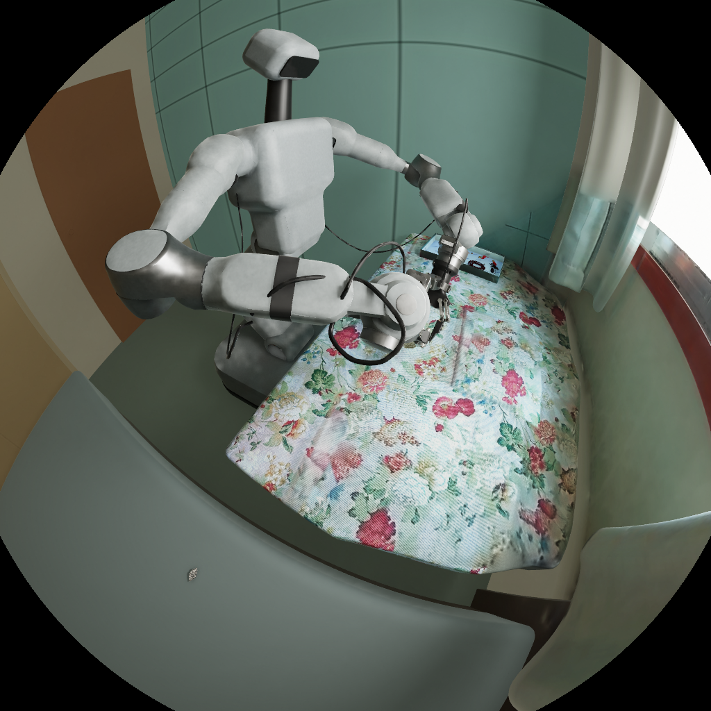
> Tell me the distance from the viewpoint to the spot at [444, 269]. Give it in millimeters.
approximately 606 mm
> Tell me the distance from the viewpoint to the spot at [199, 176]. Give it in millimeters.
approximately 357 mm
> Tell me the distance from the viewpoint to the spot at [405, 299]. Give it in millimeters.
approximately 315 mm
